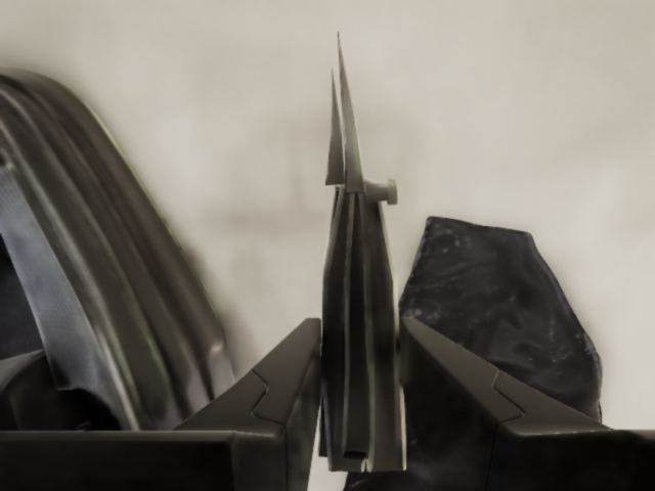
From the lens, the surface at (390, 410) is about ten centimetres away.
The z-distance from the camera to the black thread snips at (372, 427) is eleven centimetres.
Relative to the camera, the surface at (5, 180) sits at a depth of eleven centimetres.
The distance of the black thread snips at (372, 427) from the surface at (384, 276) is about four centimetres.
The z-distance from the camera to the surface at (522, 323) is eighteen centimetres.
